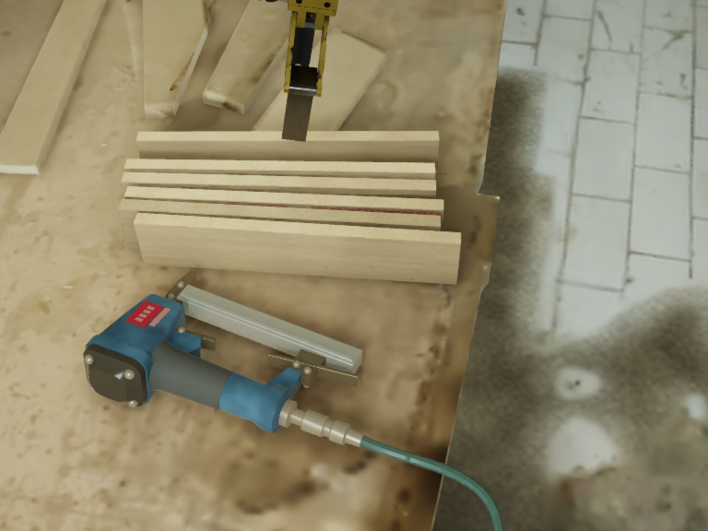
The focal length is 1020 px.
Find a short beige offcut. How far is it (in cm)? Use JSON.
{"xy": [260, 28], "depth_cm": 117.9}
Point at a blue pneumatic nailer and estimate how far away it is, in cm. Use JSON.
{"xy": [147, 336], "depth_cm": 84.6}
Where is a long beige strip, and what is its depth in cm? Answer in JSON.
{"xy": [74, 17], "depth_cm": 119.6}
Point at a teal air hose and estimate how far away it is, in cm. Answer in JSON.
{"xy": [473, 487], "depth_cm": 79.8}
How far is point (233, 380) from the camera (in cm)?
82.7
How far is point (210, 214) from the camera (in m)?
0.926
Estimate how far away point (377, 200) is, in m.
0.934
